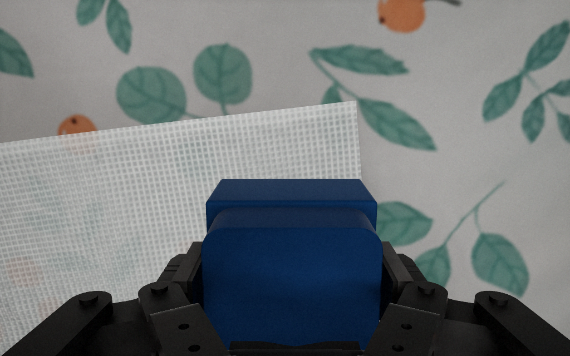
Question: Estimate the true distance between pixel <240, 52> and pixel <86, 120>. Measure in inches.
Answer: A string stretched from pixel <240, 52> to pixel <86, 120> would measure 3.5 inches.

Question: What's the range from the camera to pixel <448, 70> (inches)?
Answer: Pixel <448, 70> appears at a camera distance of 8.4 inches.

Question: the depth at pixel <269, 48> (inches)?
Answer: The range from the camera to pixel <269, 48> is 8.4 inches.

Question: Compare the depth of pixel <377, 352> and pixel <364, 100>; which is closer to the camera?
Answer: In the depth comparison of pixel <377, 352> and pixel <364, 100>, the closer one is pixel <377, 352>.

Question: Please tell me the depth of pixel <86, 120> as seen from the camera. Measure in inches.
Answer: The z-distance from the camera to pixel <86, 120> is 8.7 inches.

